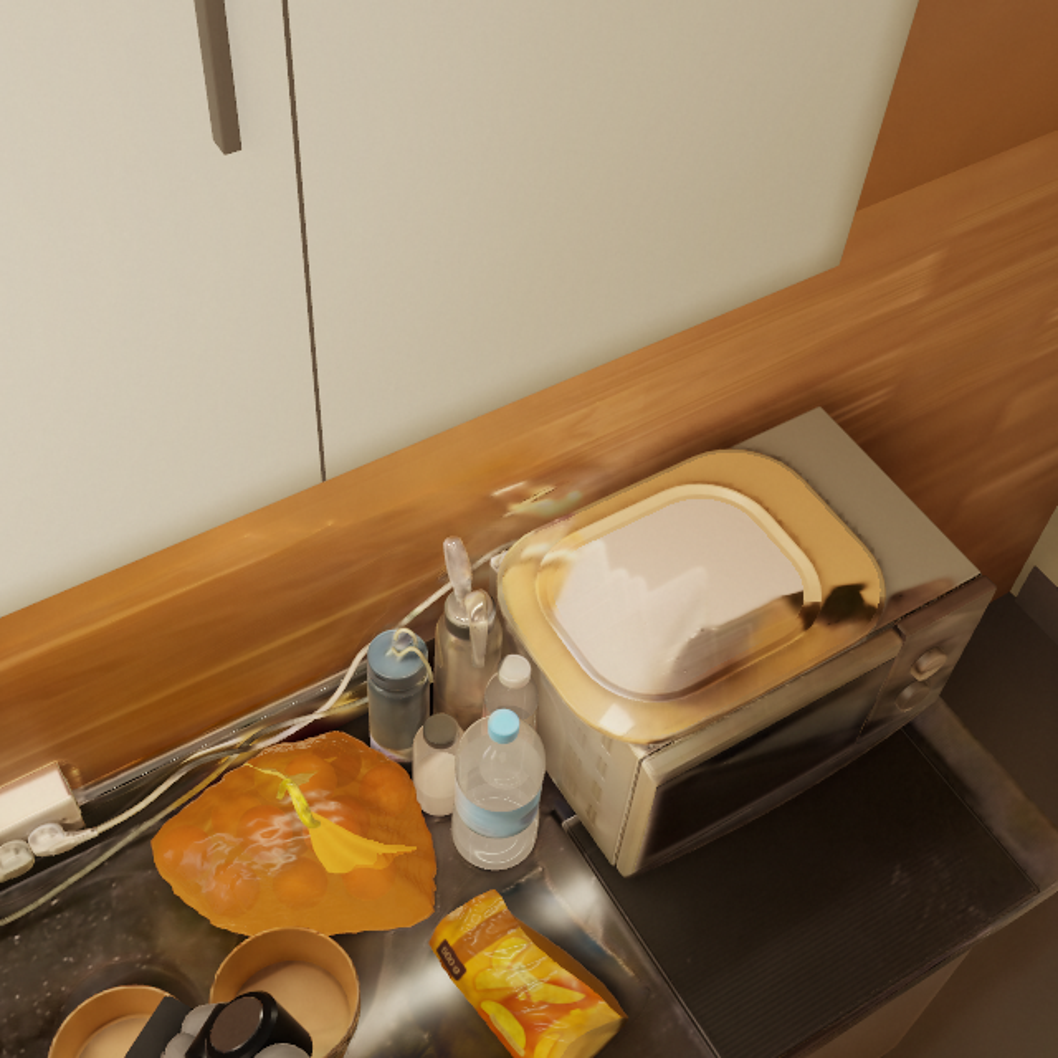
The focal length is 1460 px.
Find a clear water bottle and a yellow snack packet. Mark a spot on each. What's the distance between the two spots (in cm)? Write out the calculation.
Clear water bottle: at (481, 800), depth ≈ 144.7 cm
Yellow snack packet: at (557, 987), depth ≈ 143.4 cm
Offset across the image ≈ 19.6 cm
Depth offset = 144.7 − 143.4 = 1.3 cm
Straight-line distance = √(offset across the image² + depth offset²) = √(19.6² + 1.3²) = 19.6 cm
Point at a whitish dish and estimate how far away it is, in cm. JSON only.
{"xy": [686, 584], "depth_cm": 148.9}
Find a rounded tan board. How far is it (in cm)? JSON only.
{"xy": [812, 526], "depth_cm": 155.1}
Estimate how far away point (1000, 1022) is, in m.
2.262
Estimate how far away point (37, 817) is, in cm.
140.9
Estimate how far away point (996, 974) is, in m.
2.309
